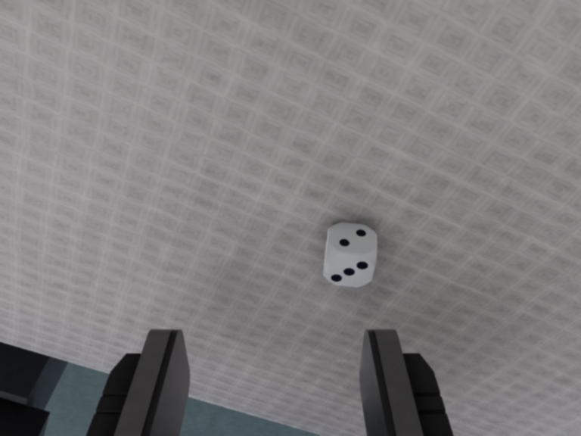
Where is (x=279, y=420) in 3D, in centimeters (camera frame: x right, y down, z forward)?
(-0.6, 11.6, 28.1)

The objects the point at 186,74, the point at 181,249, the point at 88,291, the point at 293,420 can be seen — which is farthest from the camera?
the point at 293,420

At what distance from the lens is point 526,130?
14.2 cm

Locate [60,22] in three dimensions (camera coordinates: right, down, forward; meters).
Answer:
(-0.064, -0.054, 0.135)

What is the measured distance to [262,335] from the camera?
0.226m

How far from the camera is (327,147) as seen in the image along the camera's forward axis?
0.153m

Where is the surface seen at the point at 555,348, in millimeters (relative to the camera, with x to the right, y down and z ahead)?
(113, 56, 209)

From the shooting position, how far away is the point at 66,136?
0.528 ft

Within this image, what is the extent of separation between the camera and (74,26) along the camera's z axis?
0.444 feet

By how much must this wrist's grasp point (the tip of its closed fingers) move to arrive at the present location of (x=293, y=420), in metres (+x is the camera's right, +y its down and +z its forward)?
(0.006, 0.080, 0.163)

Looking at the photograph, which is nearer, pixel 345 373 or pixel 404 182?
pixel 404 182

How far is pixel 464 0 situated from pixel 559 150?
0.183ft

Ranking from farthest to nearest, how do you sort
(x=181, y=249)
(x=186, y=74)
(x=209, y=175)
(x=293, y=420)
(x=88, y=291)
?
(x=293, y=420)
(x=88, y=291)
(x=181, y=249)
(x=209, y=175)
(x=186, y=74)

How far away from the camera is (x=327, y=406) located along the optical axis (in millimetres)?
263

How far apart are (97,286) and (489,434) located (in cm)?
21.8

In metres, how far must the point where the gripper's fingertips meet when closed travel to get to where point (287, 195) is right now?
0.068

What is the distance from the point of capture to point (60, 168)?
170 millimetres

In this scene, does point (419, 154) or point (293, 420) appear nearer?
point (419, 154)

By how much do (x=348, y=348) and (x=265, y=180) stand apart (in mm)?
101

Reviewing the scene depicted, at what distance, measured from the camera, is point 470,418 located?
256 millimetres

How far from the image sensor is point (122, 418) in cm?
9.3

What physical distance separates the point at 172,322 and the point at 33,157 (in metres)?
0.097

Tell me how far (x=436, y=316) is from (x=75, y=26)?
0.167 m

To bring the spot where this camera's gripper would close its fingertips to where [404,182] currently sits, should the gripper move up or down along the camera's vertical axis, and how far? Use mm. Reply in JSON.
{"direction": "up", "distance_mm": 48}

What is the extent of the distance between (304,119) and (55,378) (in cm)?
37.3

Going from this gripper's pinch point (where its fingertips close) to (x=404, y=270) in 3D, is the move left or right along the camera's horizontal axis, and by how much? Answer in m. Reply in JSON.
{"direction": "right", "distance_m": 0.048}

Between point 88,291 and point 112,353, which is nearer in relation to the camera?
point 88,291
